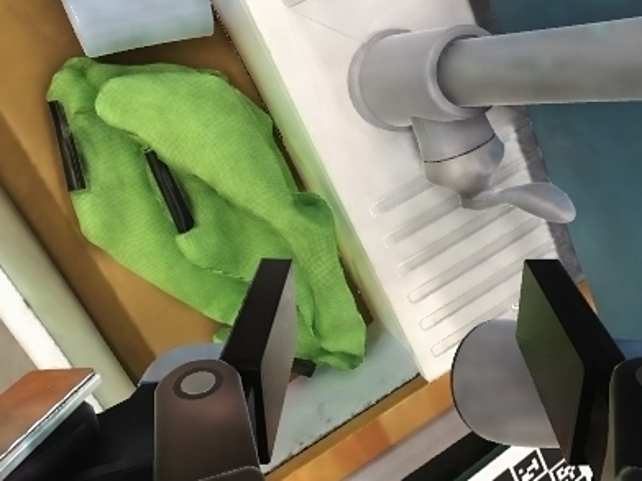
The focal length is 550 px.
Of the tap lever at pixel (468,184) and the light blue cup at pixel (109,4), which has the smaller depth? The tap lever.
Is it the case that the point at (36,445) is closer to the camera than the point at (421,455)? Yes.
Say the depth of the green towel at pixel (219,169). Around 30 cm.
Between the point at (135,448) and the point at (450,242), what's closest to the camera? The point at (135,448).
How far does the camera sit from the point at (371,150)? Around 28 cm.
